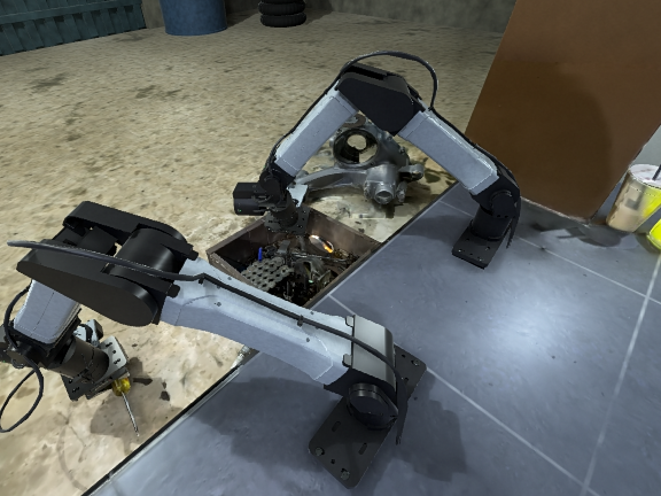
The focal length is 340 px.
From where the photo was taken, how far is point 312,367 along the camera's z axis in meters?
0.363

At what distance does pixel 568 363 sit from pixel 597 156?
0.439m

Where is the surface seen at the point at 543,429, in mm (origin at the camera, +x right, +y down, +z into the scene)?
(278, 243, 496)

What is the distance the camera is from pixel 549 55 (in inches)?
28.61

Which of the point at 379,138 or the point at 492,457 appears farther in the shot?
the point at 379,138

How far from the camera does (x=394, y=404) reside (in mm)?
398

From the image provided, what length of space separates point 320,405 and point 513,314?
375 mm

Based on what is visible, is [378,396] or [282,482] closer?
[378,396]

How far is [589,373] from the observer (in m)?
0.566

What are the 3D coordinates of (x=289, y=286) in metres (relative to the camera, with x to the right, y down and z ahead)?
(-0.094, 0.085, 0.745)

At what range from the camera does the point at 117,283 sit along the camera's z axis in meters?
0.278

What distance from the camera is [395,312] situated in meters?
0.608

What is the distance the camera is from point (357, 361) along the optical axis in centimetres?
35.6

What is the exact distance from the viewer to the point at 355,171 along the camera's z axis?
110.4cm

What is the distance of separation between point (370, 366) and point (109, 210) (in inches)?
12.37

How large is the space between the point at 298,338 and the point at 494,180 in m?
0.479

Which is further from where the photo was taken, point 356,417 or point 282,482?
point 356,417
